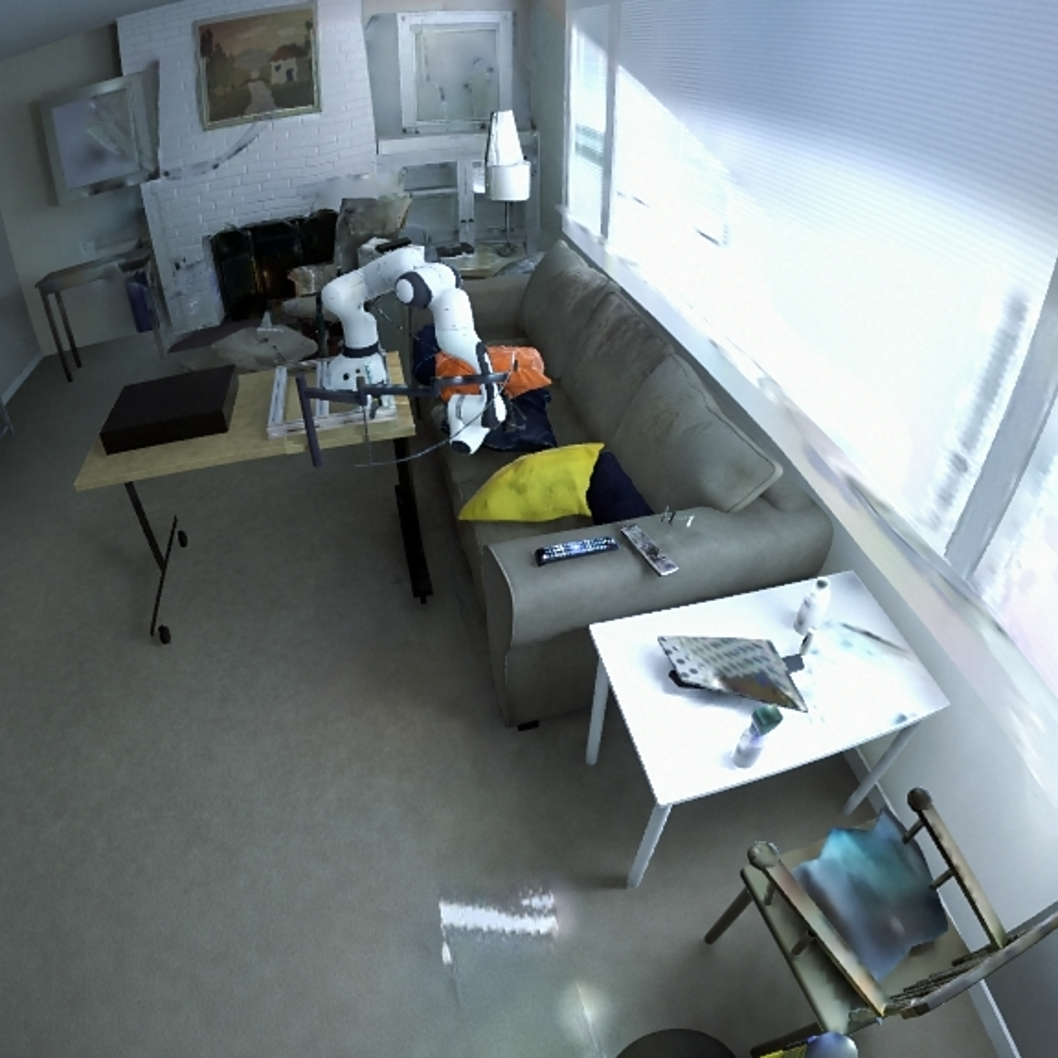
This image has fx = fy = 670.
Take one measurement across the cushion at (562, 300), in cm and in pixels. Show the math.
Physical size ≈ 44.9 cm
Edge pixels: (533, 345), (587, 264)
Size in pixels = sqrt((587 - 533)^2 + (345 - 264)^2) = 97 px
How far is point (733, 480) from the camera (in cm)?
174.6
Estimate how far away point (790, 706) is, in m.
1.357
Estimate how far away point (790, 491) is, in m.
1.817
